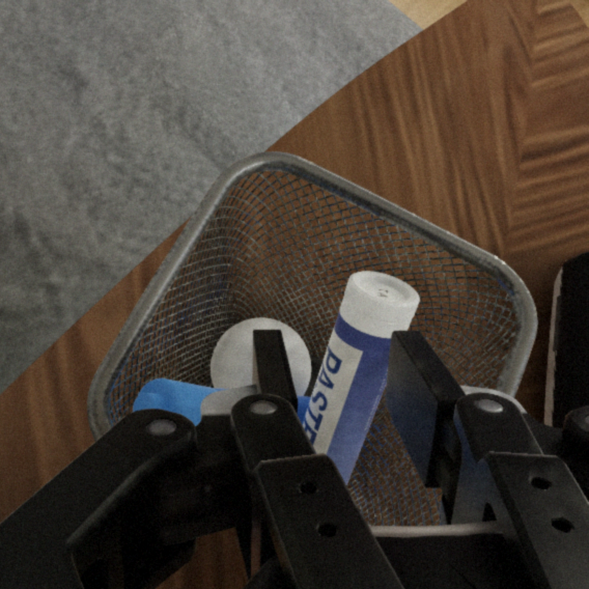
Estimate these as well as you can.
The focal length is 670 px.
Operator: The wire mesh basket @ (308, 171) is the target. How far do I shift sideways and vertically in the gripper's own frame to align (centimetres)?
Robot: left 0.2 centimetres, up 4.2 centimetres
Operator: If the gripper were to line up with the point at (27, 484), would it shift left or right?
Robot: left
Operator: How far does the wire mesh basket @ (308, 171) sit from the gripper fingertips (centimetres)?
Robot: 5.9 centimetres
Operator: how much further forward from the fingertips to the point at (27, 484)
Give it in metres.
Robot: 0.071 metres
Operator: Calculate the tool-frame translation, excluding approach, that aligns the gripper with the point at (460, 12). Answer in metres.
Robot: right 0.104 metres, up 0.091 metres
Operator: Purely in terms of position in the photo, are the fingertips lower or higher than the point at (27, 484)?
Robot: higher
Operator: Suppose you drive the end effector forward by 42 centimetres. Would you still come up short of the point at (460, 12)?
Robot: no
